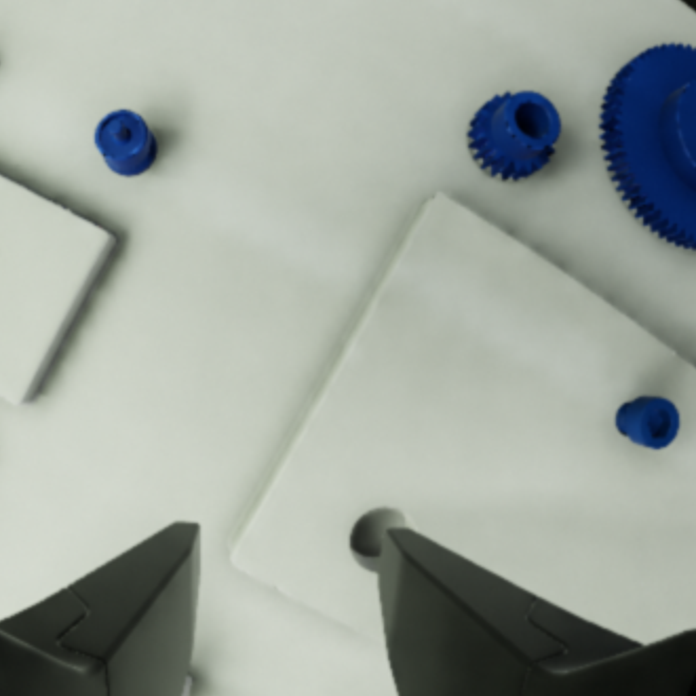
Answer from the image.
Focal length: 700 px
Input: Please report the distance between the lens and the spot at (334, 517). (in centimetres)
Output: Its depth is about 16.6 centimetres.
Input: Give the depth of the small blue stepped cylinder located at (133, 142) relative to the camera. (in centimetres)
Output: Roughly 16.0 centimetres.
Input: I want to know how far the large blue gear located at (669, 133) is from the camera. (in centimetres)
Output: Depth: 17.7 centimetres.
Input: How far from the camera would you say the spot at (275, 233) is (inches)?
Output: The spot at (275, 233) sits about 7.0 inches away.
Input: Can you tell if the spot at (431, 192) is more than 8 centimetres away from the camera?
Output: Yes
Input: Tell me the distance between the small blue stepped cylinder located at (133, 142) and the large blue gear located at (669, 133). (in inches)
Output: Around 5.6 inches, point to point.
